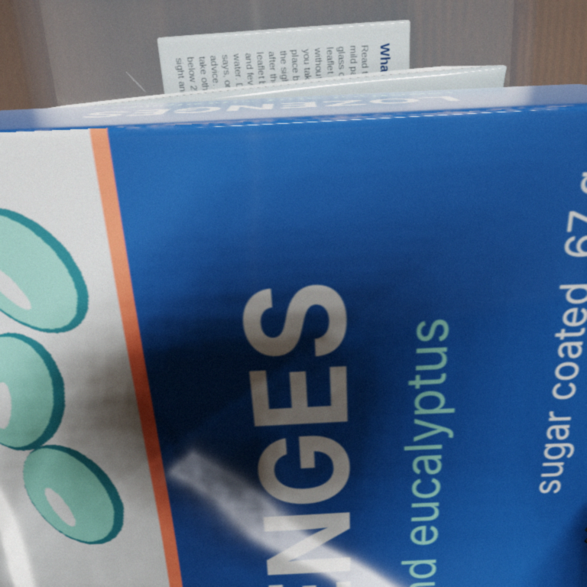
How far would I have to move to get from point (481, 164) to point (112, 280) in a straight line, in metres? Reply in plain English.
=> It's about 0.038 meters.
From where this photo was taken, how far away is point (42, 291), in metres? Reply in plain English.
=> Its depth is about 0.065 meters.
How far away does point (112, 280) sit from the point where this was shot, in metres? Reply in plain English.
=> Around 0.064 meters.
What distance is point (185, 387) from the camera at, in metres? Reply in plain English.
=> Roughly 0.069 meters.
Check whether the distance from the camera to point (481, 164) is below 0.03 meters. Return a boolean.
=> False
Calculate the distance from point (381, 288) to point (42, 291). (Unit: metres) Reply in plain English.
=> Approximately 0.035 meters.
